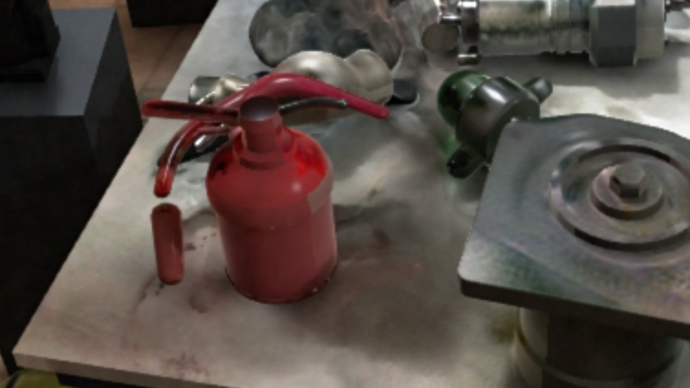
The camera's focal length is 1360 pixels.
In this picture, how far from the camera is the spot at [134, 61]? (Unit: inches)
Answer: 67.3 inches
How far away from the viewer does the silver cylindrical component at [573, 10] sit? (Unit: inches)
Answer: 40.2 inches
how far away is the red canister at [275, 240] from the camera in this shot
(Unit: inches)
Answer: 33.6 inches
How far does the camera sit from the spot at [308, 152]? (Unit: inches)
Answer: 33.6 inches
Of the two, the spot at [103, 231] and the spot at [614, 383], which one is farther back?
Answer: the spot at [103, 231]
